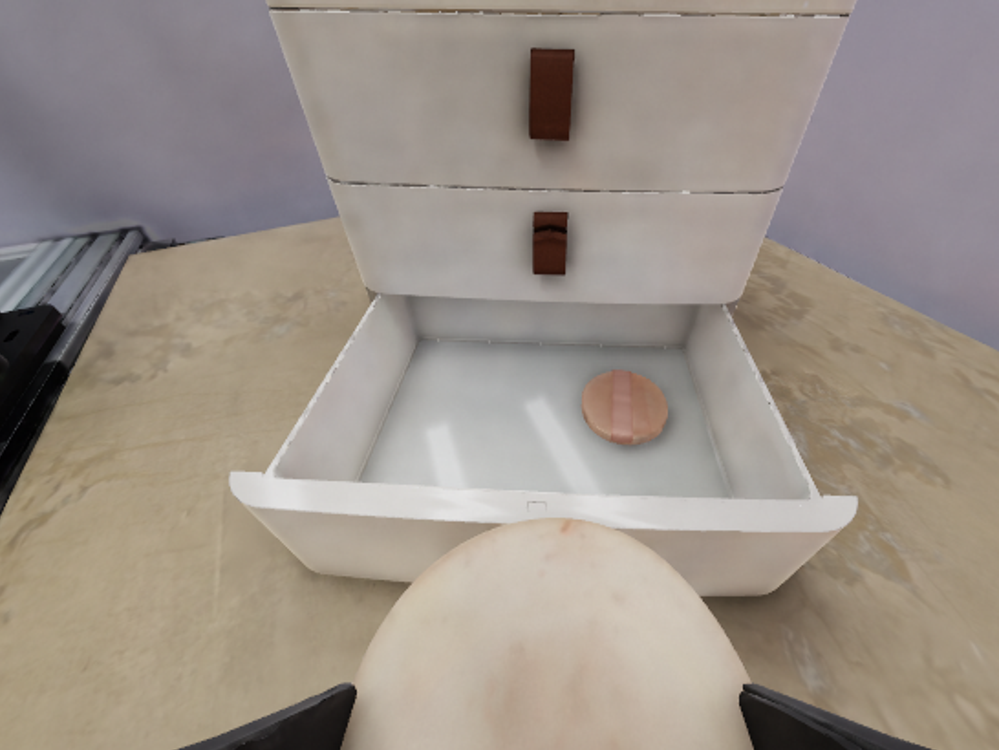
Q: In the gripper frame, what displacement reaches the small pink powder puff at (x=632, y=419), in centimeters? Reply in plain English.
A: The hand-frame displacement from the fingertips to the small pink powder puff at (x=632, y=419) is 5.6 centimeters right, 1.8 centimeters down and 18.0 centimeters forward.
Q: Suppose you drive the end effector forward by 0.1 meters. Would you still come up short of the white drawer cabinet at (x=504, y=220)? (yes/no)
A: Yes.
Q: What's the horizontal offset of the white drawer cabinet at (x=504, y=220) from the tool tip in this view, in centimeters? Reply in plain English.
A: The lateral offset of the white drawer cabinet at (x=504, y=220) from the gripper fingertips is 2.7 centimeters left.
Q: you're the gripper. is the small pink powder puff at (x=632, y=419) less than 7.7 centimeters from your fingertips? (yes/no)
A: No.
